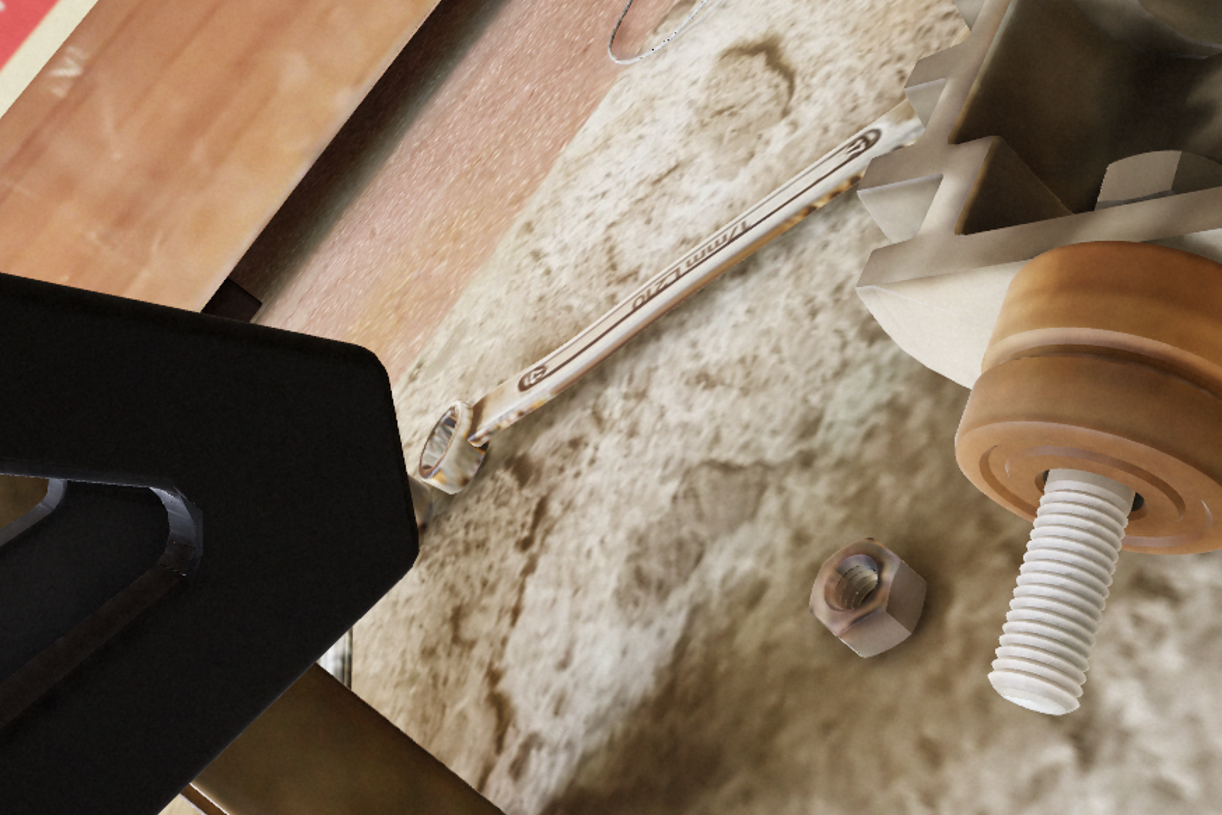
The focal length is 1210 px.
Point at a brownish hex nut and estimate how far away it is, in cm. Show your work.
Location: (827, 600)
Edge pixels: (825, 560), (910, 634)
Size in the image = √((910 - 825)² + (634 - 560)²) = 113 px
Real size ≈ 2.0 cm
Depth = focal length × real size / size in the image = 1210 × 2.0 / 113 = 21.4 cm
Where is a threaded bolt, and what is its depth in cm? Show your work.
Location: (1042, 672)
Edge pixels: (1028, 708), (1097, 473)
Size in the image = √((1097 - 1028)² + (708 - 473)²) = 245 px
Real size ≈ 2.8 cm
Depth = focal length × real size / size in the image = 1210 × 2.8 / 245 = 13.8 cm
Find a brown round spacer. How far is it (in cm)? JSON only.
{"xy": [1110, 373], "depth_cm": 13.4}
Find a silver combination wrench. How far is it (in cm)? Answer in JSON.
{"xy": [587, 350], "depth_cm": 32.9}
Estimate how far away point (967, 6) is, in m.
0.216
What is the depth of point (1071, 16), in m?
0.207
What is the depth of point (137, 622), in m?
0.065
